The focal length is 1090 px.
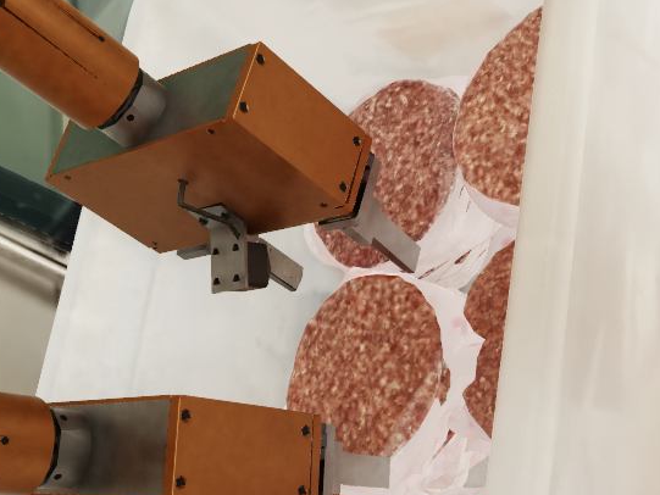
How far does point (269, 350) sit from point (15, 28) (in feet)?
0.97

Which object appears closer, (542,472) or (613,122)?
(542,472)

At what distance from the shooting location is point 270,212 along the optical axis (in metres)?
0.55

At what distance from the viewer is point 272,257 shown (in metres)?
0.65

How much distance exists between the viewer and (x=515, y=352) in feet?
1.28

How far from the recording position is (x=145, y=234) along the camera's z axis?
616 millimetres

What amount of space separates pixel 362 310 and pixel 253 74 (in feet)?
0.64

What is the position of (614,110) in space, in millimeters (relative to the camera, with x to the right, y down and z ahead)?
(126, -61, 486)

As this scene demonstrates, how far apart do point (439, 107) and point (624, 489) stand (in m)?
0.29

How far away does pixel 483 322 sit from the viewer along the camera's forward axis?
0.60 m

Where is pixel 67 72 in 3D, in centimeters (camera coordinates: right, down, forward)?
(-11.8, -7.9, 49.7)

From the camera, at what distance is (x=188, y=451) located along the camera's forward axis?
1.441 feet

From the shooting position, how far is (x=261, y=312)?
70.9 cm

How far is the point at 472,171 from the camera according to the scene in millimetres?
596

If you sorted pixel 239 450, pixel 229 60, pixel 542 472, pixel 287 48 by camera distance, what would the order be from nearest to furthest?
pixel 542 472
pixel 239 450
pixel 229 60
pixel 287 48

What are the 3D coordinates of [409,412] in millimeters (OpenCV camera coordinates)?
(43, 90, 590)

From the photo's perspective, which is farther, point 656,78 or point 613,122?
point 656,78

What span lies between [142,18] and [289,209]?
0.694ft

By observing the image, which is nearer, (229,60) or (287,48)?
(229,60)

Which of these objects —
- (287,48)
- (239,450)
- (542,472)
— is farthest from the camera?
(287,48)

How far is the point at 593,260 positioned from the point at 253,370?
297mm

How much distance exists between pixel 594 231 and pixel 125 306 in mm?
298

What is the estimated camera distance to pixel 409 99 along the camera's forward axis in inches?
27.36
